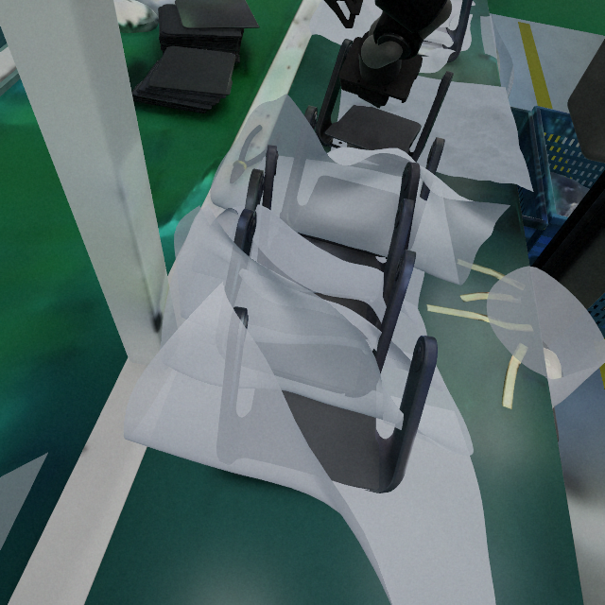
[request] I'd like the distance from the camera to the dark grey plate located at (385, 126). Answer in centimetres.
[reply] 78.9
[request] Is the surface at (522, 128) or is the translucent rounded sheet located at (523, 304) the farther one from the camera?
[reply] surface at (522, 128)
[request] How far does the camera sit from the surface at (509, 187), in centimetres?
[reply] 74.7
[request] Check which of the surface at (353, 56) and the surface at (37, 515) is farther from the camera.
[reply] surface at (353, 56)
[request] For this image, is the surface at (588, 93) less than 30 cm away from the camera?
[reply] No.
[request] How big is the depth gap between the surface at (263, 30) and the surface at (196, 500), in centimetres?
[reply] 59.1
